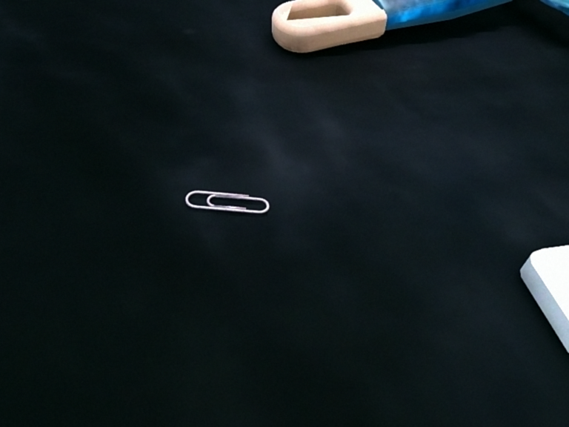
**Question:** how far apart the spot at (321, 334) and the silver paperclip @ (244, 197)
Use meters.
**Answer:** 0.052 m

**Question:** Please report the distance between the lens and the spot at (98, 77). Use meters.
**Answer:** 0.207 m

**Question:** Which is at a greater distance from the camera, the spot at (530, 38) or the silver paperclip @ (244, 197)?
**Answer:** The spot at (530, 38)

